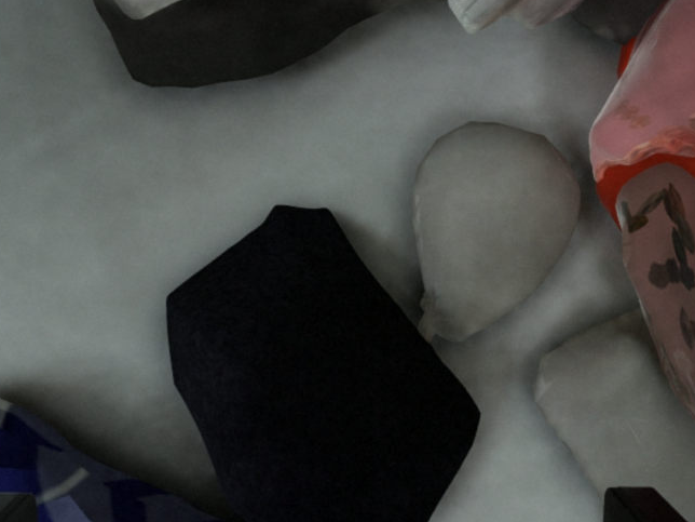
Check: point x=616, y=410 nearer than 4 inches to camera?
No.

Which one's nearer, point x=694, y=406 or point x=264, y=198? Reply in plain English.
Of point x=694, y=406 and point x=264, y=198, nearest the camera position is point x=694, y=406.

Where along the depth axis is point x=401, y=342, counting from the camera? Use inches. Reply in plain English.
The distance between the camera and point x=401, y=342 comes out to 6.3 inches.

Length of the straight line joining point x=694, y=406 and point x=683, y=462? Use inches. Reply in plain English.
Going straight from point x=694, y=406 to point x=683, y=462 covers 0.8 inches.

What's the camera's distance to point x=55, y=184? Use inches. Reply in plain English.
By my estimate, point x=55, y=184 is 7.4 inches from the camera.

